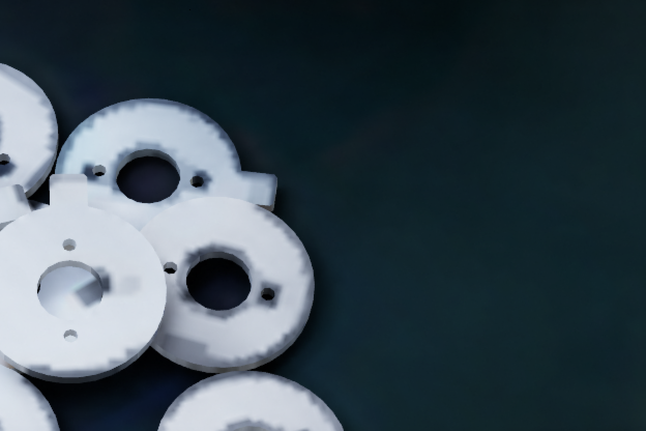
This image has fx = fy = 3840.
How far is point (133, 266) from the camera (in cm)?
54.7
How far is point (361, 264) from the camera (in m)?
0.554
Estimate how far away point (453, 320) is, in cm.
54.8
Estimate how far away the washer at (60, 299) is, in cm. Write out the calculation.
Physical size ≈ 2.8 cm
Edges: (3, 358), (134, 226)
Size in pixels = √((134 − 3)² + (358 − 226)²) = 186 px
Depth = focal length × physical size / size in pixels = 3840 × 2.8 / 186 = 57.8 cm
